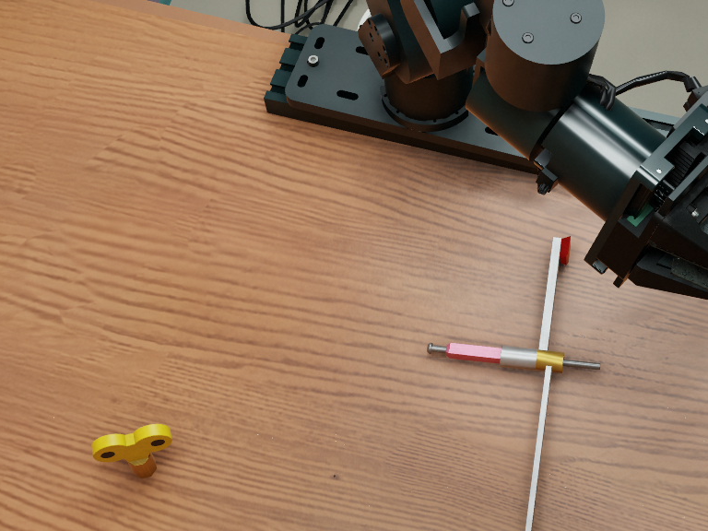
Is the rod at <541, 356> less than 600mm away from where the picture was taken? Answer yes or no.
no
How far into the scene is the key at <155, 441>, counting from the camera? Tell me briefly.
1014mm from the camera.
I'm checking: the surface at <561, 277> further than 2200mm from the camera? Answer yes or no.
no
how far away is the rod at <541, 356> from the key at <155, 441>
Tell me briefly.
Somewhere around 254mm.
Please compare the surface at <39, 381> and the surface at <601, 40> and say which is nearer to the camera. Tell me briefly.
Looks like the surface at <39, 381>.
What depth does the camera see the surface at <567, 395> at? Tell me briefly.
1051mm.
